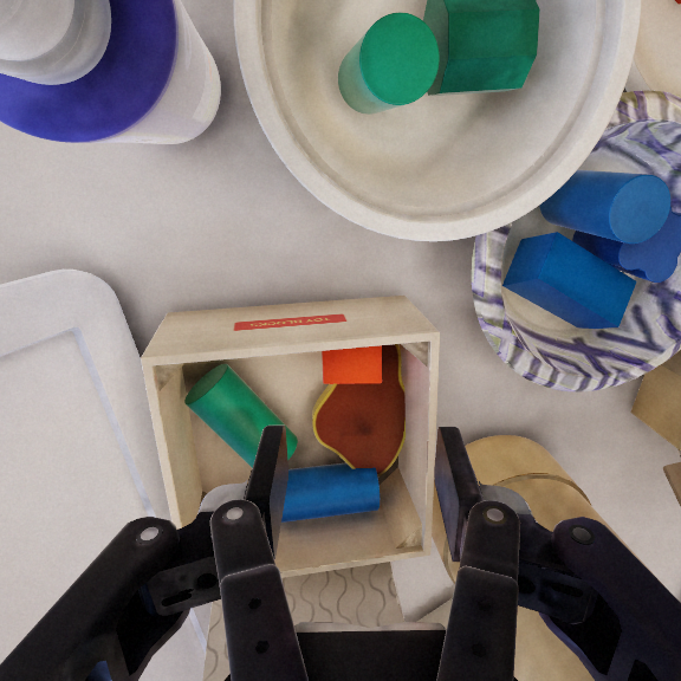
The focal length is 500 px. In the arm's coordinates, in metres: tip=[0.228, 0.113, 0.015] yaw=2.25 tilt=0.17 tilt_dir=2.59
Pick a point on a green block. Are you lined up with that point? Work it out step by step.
Green block: pixel (399, 43)
Spot straight below the gripper: (330, 353)
Error right in the picture ≈ 0.023 m
Error up in the picture ≈ 0.128 m
Picture right, in the arm's axes = (cos(yaw), sin(yaw)) = (cos(2.25), sin(2.25)) = (-0.628, 0.778)
Picture up, in the arm's axes = (-sin(yaw), cos(yaw)) = (-0.778, -0.628)
Move = error right × picture right + error up × picture up = 0.023 × (-0.628, 0.778) + 0.128 × (-0.778, -0.628) = (-0.114, -0.062) m
New position = tip + move = (0.228, 0.113) + (-0.114, -0.062) = (0.114, 0.051) m
Length of the move = √((-0.114)² + (-0.062)²) = 0.130 m
Lined up (within 0.02 m)? 0.130 ≥ 0.02, so no
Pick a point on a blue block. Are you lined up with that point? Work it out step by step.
Blue block: pixel (648, 198)
Spot straight below the gripper: (330, 353)
Error right in the picture ≈ 0.137 m
Error up in the picture ≈ 0.074 m
Picture right, in the arm's axes = (cos(yaw), sin(yaw)) = (cos(2.25), sin(2.25)) = (-0.628, 0.778)
Picture up, in the arm's axes = (-sin(yaw), cos(yaw)) = (-0.778, -0.628)
Move = error right × picture right + error up × picture up = 0.137 × (-0.628, 0.778) + 0.074 × (-0.778, -0.628) = (-0.144, 0.060) m
New position = tip + move = (0.228, 0.113) + (-0.144, 0.060) = (0.084, 0.173) m
Length of the move = √((-0.144)² + 0.060²) = 0.156 m
Lined up (within 0.02 m)? 0.156 ≥ 0.02, so no
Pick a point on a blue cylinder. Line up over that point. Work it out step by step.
Blue cylinder: pixel (358, 490)
Spot straight below the gripper: (330, 353)
Error right in the picture ≈ 0.017 m
Error up in the picture ≈ -0.089 m
Picture right, in the arm's axes = (cos(yaw), sin(yaw)) = (cos(2.25), sin(2.25)) = (-0.628, 0.778)
Picture up, in the arm's axes = (-sin(yaw), cos(yaw)) = (-0.778, -0.628)
Move = error right × picture right + error up × picture up = 0.017 × (-0.628, 0.778) + (-0.089) × (-0.778, -0.628) = (0.059, 0.069) m
New position = tip + move = (0.228, 0.113) + (0.059, 0.069) = (0.287, 0.182) m
Length of the move = √(0.059² + 0.069²) = 0.091 m
Lined up already (within 0.02 m)? 0.091 ≥ 0.02, so no
